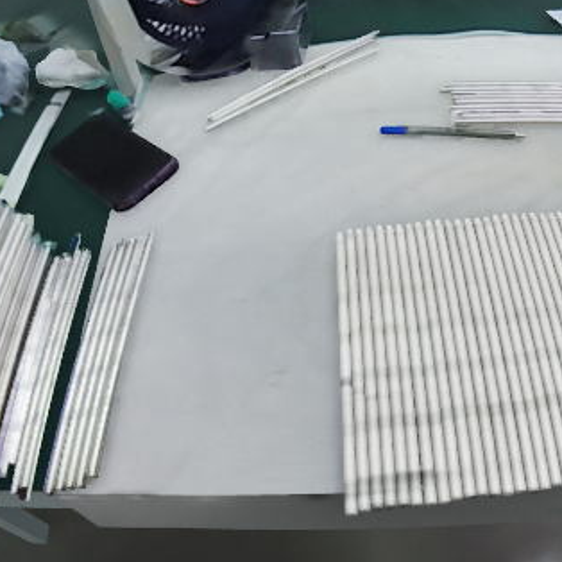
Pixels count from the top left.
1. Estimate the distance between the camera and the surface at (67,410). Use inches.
16.4
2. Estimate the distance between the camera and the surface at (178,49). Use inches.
24.1
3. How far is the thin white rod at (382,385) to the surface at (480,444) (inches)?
3.0
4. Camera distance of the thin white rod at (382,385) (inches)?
15.1
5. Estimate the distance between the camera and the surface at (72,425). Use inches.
16.0
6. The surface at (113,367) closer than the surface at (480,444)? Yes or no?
No
